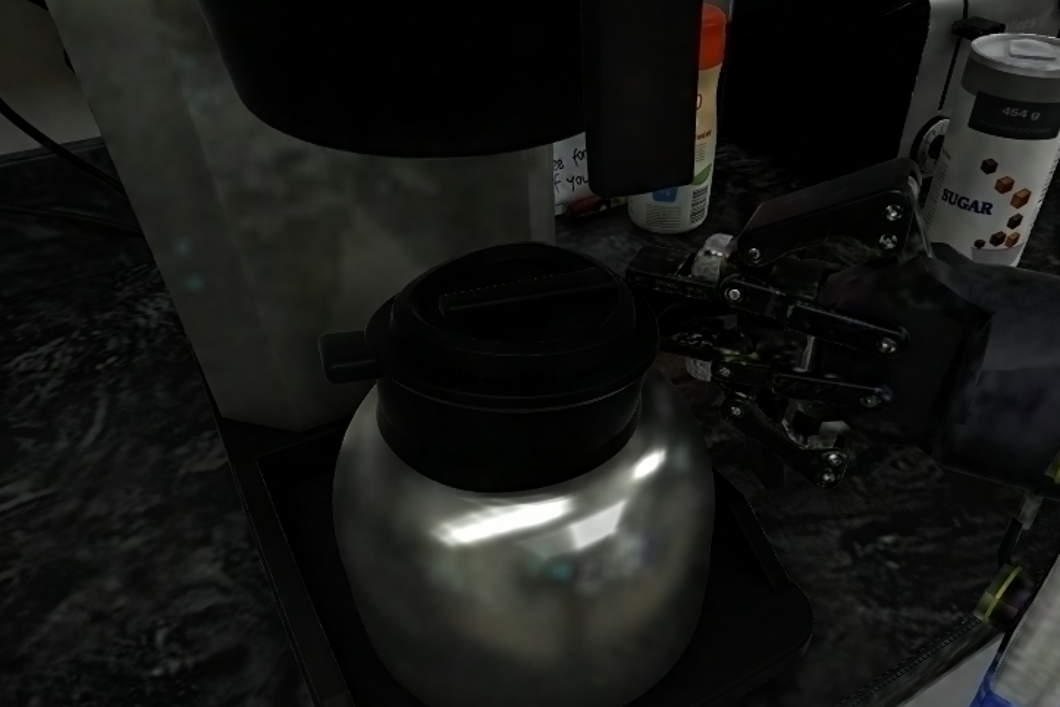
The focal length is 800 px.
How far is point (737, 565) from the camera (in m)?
0.405
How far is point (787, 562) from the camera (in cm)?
42.9
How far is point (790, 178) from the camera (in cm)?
78.8
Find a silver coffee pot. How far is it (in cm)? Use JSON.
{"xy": [605, 518], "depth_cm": 28.6}
